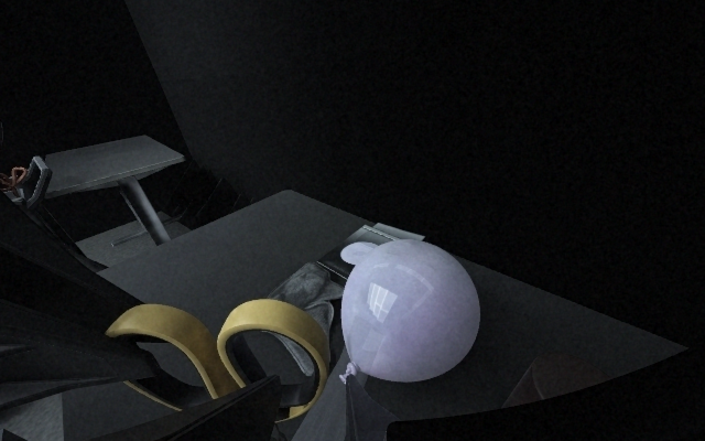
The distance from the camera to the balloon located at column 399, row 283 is 27 centimeters.
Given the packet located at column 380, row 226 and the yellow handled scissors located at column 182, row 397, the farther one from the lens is the packet.
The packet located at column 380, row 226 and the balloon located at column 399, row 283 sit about 37 centimeters from each other.
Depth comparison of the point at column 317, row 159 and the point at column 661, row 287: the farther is the point at column 317, row 159.
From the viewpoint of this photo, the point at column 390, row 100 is 84 centimeters away.
